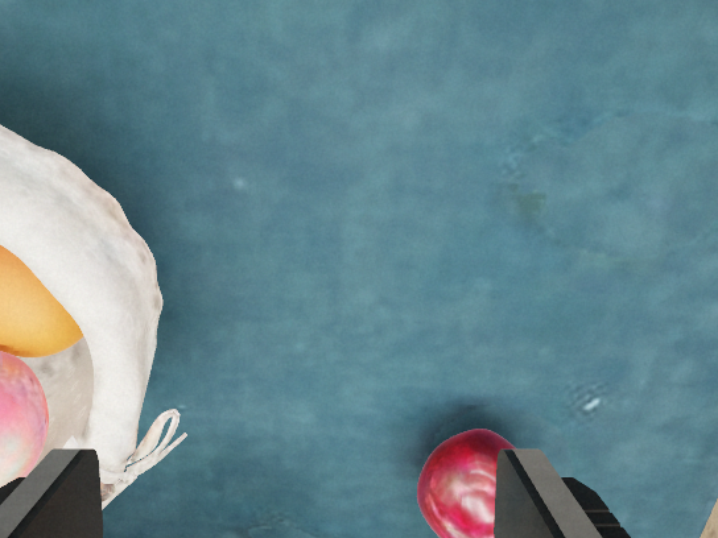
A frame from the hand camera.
Q: In this picture, how far from the camera is the spot at column 474, row 476, in cm? Round it. Format: JSON
A: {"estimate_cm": 42}
Q: Checking: how far is the spot at column 86, row 182 from my camera right now, in cm? Round it. Format: JSON
A: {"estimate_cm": 31}
Q: Range to the spot at column 53, row 224, in cm? Round it. Format: JSON
A: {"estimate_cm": 28}
Q: Which is closest to the camera between the spot at column 16, row 235 and the spot at column 12, row 264? Format: JSON
A: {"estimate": "spot at column 16, row 235"}
Q: What depth would a depth sensor at the camera report for the spot at column 466, row 488, in cm? Round it. Format: JSON
A: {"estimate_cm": 42}
Q: What is the Euclidean distance between the spot at column 474, row 476 and the spot at column 53, row 224, in cm? Round it. Format: JSON
A: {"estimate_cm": 28}
Q: distance camera the spot at column 83, row 201
In cm, please. Round it. Format: JSON
A: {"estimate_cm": 30}
